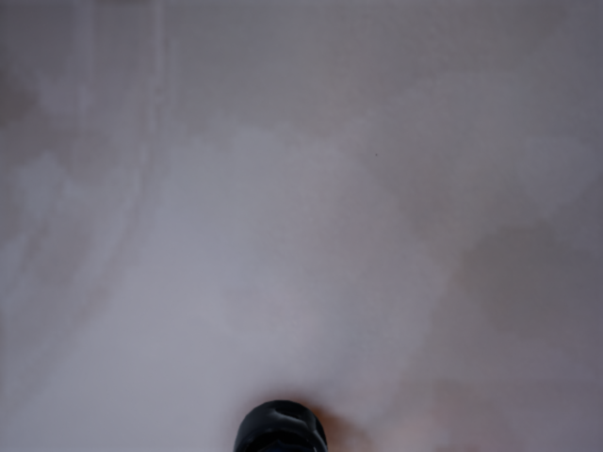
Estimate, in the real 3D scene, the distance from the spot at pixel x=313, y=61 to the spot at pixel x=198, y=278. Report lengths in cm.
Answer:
4.2 centimetres
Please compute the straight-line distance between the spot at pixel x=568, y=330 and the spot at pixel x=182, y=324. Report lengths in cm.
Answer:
7.0 centimetres
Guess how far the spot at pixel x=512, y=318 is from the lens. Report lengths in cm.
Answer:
12.0 centimetres
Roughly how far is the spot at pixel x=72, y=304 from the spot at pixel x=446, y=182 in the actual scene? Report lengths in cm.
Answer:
6.9 centimetres
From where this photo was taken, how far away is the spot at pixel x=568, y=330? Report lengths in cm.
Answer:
12.1 centimetres
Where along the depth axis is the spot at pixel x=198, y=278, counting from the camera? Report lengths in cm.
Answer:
11.8 centimetres
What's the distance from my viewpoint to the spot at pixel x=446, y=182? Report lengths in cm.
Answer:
11.6 centimetres
